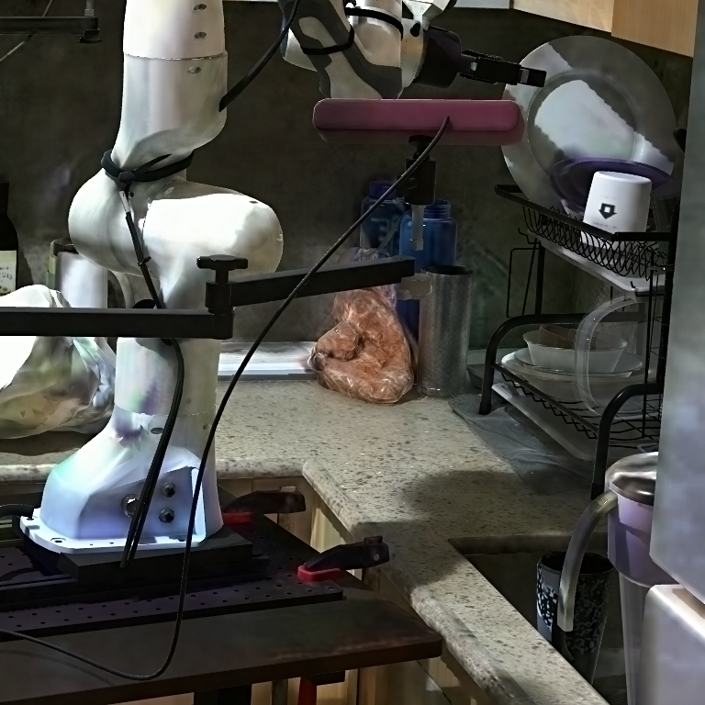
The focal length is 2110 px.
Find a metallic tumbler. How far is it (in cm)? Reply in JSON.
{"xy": [435, 379], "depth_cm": 312.9}
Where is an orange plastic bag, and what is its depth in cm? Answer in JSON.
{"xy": [365, 363], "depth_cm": 312.5}
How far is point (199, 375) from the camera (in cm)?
227.9
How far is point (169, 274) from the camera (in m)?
2.230
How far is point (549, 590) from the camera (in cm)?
239.6
